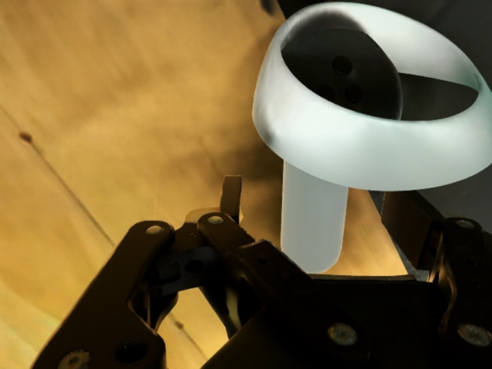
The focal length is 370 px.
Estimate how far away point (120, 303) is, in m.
0.08
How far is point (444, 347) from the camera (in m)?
0.07
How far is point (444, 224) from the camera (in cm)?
11.8
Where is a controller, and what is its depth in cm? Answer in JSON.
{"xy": [330, 132], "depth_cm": 12.7}
